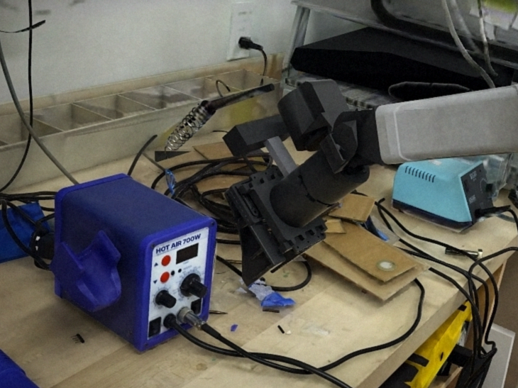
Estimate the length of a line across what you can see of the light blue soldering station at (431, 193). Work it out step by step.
Physical span ≈ 17.1 cm
Endpoints: (392, 191), (491, 197)
Apparent span = sqrt((491 - 392)^2 + (197 - 191)^2) = 99 px
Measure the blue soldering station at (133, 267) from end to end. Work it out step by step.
Physical span ≈ 20.1 cm
Endpoints: (130, 176), (136, 348)
Apparent span = sqrt((136 - 130)^2 + (348 - 176)^2) = 172 px
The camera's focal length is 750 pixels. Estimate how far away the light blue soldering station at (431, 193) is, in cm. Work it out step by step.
Depth = focal length * physical span / apparent span = 750 * 17.1 / 99 = 129.5 cm
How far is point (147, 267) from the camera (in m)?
0.76
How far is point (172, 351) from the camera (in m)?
0.82
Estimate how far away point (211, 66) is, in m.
1.63
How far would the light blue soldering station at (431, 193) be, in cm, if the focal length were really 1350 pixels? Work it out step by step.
Depth = focal length * physical span / apparent span = 1350 * 17.1 / 99 = 233.2 cm
